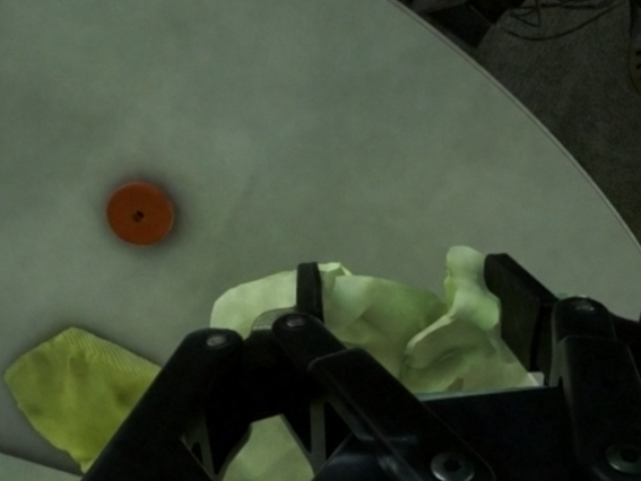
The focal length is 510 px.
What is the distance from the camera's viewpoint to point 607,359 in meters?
0.096

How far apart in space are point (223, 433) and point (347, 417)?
0.043 m

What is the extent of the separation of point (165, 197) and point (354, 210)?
0.366 feet

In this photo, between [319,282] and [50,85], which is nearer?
[319,282]

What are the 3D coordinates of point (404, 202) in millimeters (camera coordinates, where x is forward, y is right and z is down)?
(315, 51, -22)

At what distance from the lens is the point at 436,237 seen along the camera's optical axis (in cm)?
32.4

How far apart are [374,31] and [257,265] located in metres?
0.152

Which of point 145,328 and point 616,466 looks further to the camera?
point 145,328

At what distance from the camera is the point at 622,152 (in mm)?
1061

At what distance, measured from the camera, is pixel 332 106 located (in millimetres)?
294

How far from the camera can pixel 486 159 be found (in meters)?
0.309

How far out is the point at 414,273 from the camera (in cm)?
33.1

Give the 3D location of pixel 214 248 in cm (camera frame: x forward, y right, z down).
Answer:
(31.8, -6.6, 0.6)

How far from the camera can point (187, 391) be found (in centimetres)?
9.7

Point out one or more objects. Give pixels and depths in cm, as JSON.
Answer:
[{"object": "orange disc", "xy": [130, 220], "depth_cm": 29.7}]

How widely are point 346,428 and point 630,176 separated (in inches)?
46.52

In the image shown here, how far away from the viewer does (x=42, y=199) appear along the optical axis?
30.2 cm

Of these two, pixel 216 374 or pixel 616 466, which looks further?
pixel 216 374
